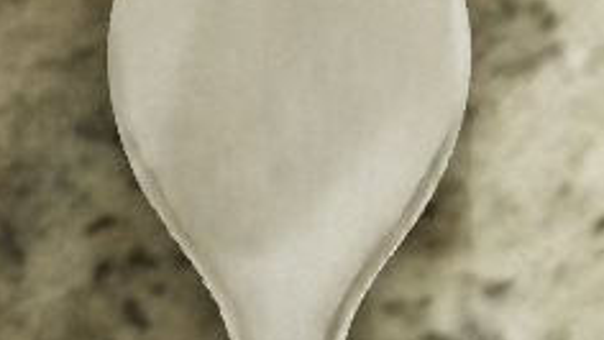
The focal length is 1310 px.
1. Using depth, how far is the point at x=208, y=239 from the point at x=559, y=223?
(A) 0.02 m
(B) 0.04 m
(B)
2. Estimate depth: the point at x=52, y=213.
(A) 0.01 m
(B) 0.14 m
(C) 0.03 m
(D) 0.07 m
(B)
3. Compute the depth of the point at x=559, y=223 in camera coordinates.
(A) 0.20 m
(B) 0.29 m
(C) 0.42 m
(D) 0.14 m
(D)
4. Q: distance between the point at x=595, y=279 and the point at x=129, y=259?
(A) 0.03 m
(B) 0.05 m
(B)
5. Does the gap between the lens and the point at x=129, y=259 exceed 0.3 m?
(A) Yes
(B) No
(B)
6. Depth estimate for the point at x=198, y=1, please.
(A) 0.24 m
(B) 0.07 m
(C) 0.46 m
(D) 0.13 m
(D)
